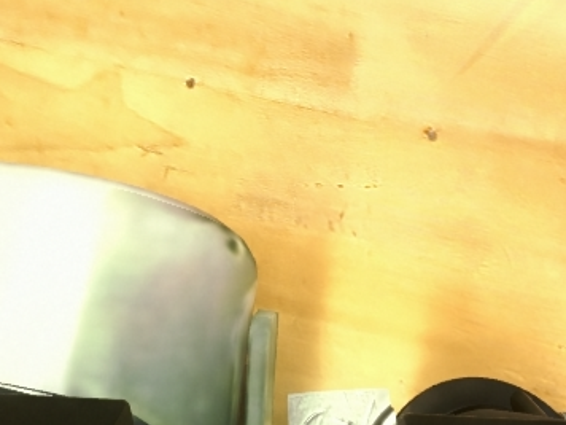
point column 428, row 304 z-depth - 222 mm
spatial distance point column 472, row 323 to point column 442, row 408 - 44 mm
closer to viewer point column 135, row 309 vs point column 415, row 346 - Point column 135, row 309
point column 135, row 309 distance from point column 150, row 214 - 29 mm
